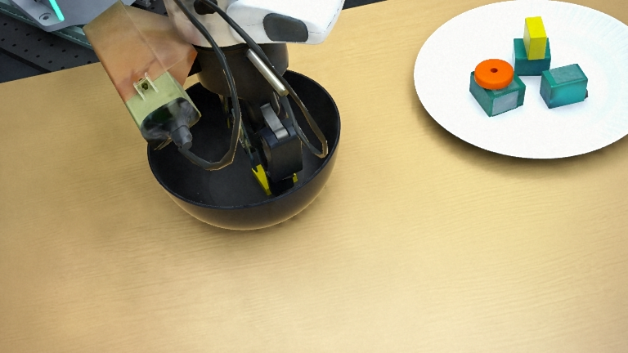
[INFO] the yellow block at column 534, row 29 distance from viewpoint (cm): 72
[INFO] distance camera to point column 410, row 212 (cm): 67
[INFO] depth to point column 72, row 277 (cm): 67
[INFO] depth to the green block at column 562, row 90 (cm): 71
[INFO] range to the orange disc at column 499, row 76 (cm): 71
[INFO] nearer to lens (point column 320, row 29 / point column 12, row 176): point column 320, row 29
